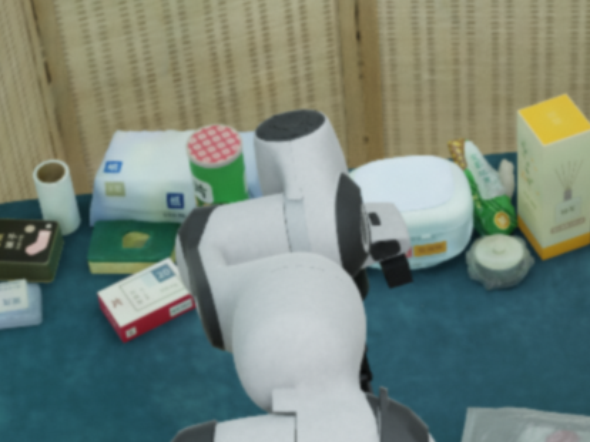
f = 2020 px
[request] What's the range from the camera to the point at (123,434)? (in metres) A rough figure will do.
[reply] Approx. 2.4 meters
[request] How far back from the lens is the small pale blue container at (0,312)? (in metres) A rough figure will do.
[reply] Approx. 2.6 meters
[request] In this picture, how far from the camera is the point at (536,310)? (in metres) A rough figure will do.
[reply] Approx. 2.5 meters
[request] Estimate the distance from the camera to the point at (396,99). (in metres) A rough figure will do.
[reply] Approx. 3.3 meters
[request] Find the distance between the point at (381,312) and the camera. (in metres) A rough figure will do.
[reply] Approx. 2.5 meters
